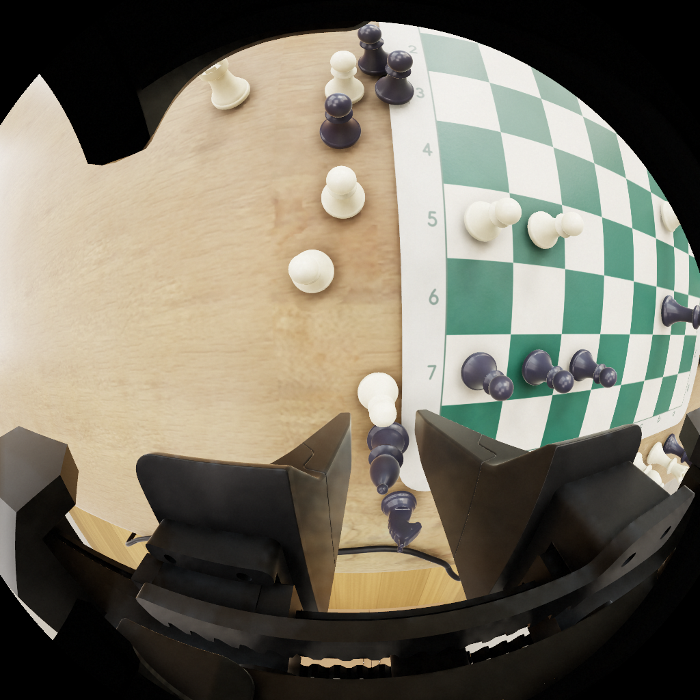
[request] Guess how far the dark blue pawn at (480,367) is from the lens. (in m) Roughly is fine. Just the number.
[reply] 0.13
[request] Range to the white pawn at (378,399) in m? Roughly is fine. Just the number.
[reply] 0.12
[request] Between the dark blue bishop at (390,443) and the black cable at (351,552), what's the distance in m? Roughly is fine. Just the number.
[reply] 0.11
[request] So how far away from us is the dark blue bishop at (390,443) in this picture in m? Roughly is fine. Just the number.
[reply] 0.14
